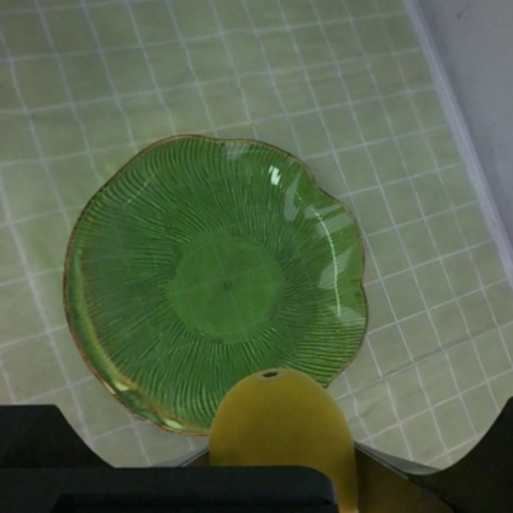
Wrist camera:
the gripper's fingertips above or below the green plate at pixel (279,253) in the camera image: below
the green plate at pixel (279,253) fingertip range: 179 mm
